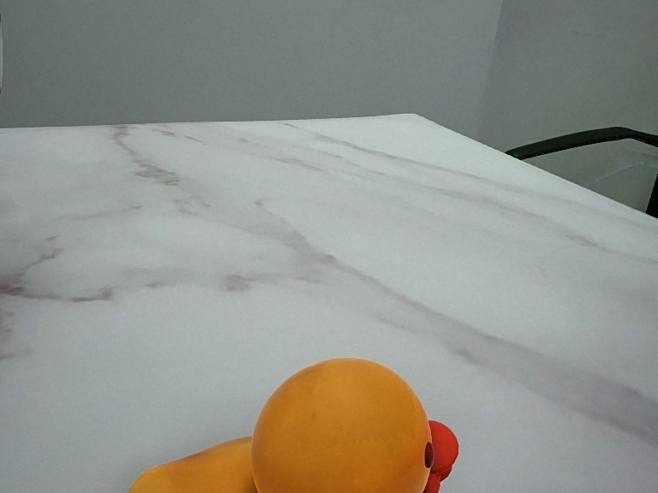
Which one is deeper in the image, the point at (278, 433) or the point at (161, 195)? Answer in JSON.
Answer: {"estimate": "point at (161, 195)"}
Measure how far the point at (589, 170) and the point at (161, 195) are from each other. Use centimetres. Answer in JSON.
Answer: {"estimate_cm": 124.3}
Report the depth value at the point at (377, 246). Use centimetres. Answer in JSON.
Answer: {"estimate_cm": 32.9}
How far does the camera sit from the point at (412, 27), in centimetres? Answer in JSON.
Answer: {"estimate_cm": 146.8}
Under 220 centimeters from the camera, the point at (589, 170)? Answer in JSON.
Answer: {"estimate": true}
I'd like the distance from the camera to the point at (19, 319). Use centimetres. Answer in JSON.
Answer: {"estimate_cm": 23.6}
